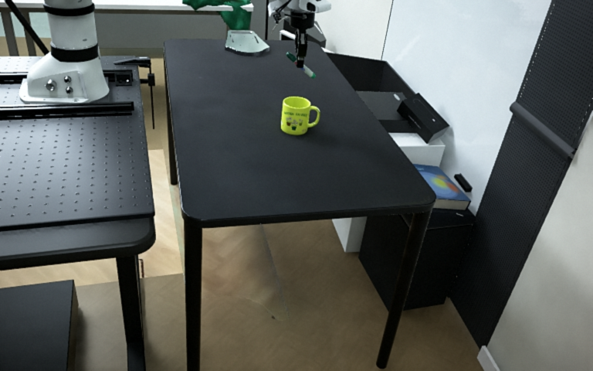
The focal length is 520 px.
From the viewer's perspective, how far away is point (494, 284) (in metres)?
1.84

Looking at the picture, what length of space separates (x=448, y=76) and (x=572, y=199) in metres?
0.82

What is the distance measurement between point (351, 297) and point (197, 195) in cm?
101.0

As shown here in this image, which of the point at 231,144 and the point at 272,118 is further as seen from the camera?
the point at 272,118

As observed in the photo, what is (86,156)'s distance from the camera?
3.980 feet

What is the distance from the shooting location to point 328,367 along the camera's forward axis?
182.9cm

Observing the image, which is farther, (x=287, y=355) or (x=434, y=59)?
(x=434, y=59)

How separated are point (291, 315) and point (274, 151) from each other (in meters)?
0.75

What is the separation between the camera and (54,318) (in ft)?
5.66

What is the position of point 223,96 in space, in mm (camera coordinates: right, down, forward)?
(-257, -314, 1846)

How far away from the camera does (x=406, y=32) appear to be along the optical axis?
2488 mm

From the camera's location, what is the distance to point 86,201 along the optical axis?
3.527 ft

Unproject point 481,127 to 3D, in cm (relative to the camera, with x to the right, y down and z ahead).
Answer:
(66.9, -20.8, 189.4)

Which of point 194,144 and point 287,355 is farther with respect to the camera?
point 287,355

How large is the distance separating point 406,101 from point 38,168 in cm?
142.5

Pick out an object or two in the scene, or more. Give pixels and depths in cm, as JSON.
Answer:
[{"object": "black box", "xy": [427, 115], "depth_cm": 209.4}, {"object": "yellow cup", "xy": [298, 116], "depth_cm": 161.8}, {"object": "silver metal plate", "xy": [242, 43], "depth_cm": 225.9}]

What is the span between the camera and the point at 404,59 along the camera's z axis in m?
2.52

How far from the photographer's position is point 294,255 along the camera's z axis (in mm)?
2296
